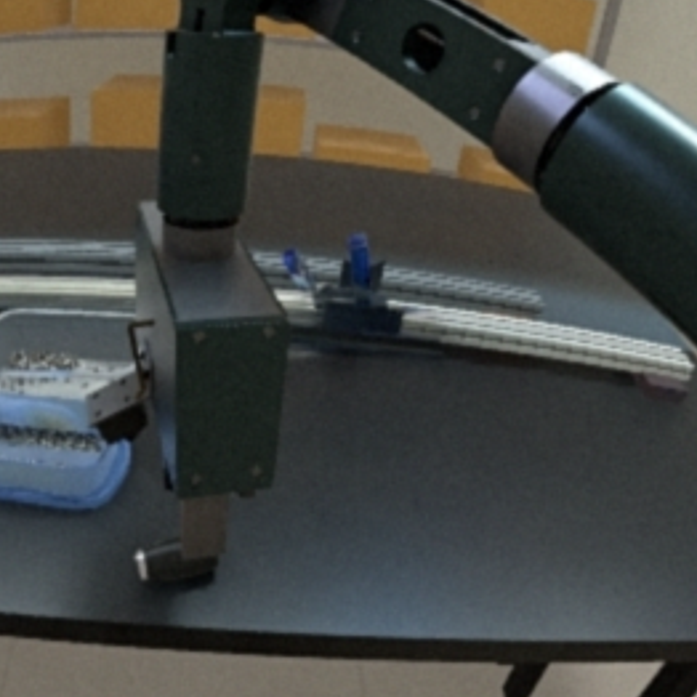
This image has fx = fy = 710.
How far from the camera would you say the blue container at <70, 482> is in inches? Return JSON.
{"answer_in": 18.1}

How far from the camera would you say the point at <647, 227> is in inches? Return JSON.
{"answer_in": 7.2}

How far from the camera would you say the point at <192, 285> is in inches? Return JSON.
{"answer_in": 11.2}

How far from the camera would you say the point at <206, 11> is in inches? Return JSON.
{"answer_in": 10.2}

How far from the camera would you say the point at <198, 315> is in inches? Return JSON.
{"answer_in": 10.4}

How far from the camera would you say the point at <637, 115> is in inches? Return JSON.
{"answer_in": 7.3}

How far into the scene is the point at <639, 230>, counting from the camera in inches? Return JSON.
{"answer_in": 7.3}

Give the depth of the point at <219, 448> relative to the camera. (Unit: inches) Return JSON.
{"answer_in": 11.3}

